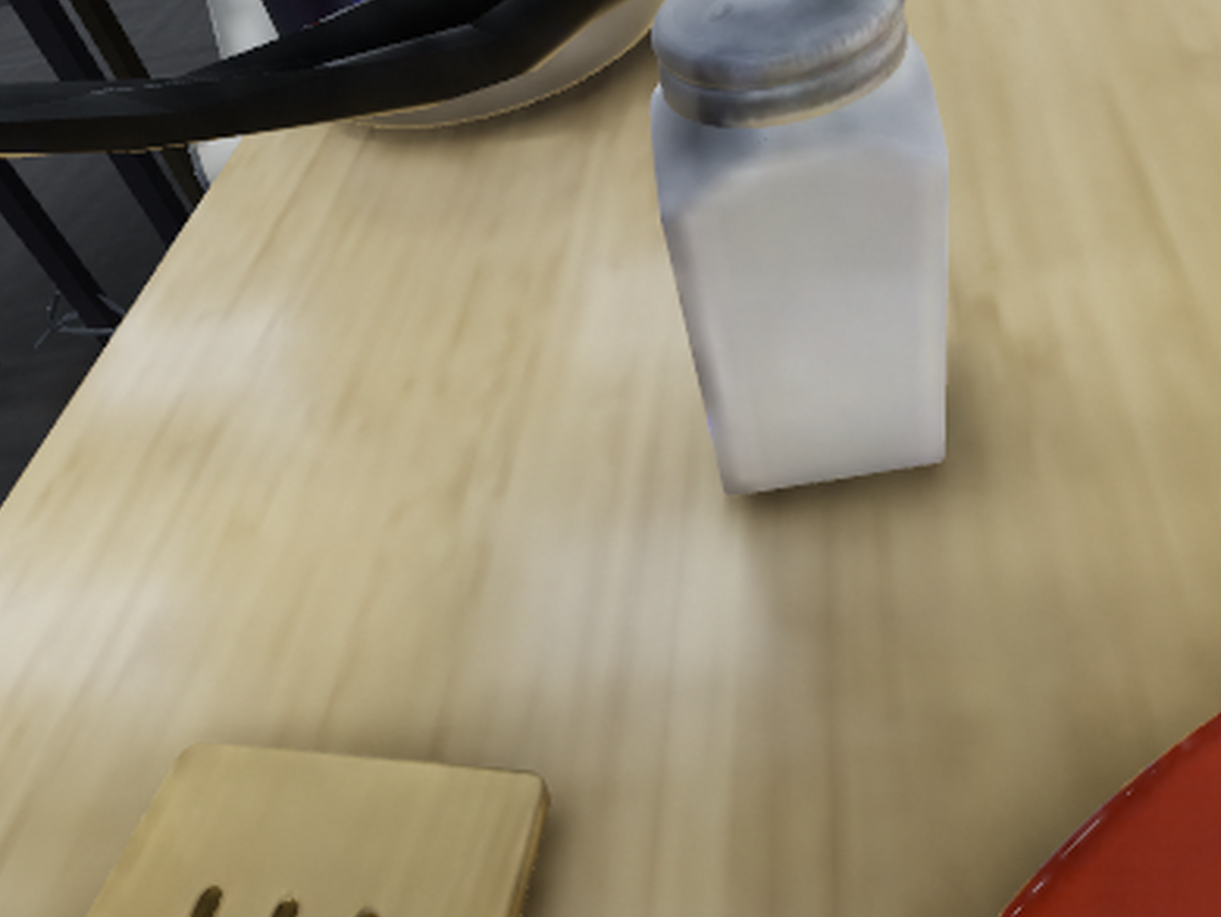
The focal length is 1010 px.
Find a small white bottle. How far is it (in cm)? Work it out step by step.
Location: (859, 158)
Edge pixels: (664, 240), (948, 208)
Span in pixels = √((948 - 664)² + (240 - 208)²) = 286 px
True span ≈ 3.5 cm
Distance = focal length · true span / span in pixels = 1010 · 3.5 / 286 = 12.4 cm
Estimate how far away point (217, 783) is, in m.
0.144
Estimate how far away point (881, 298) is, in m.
0.135
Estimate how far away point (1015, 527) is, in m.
0.149
